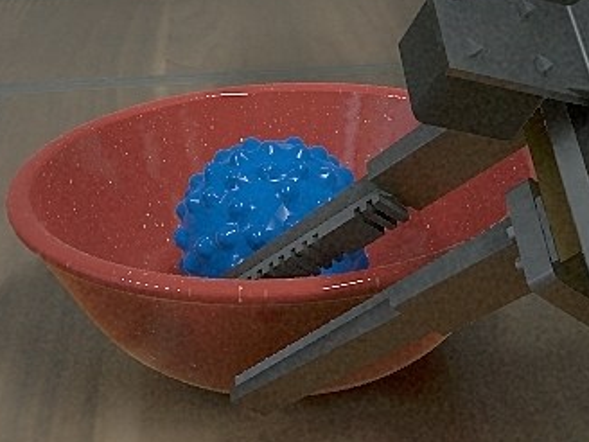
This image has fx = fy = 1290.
When point (210, 360) and point (193, 83) are compared by distance to the camera, the closer is point (210, 360).
Point (492, 2) appears at a camera distance of 262 millimetres.
The camera sees point (219, 290) at a depth of 319 millimetres.
Point (212, 31) and point (543, 275) sit about 537 millimetres from each other.
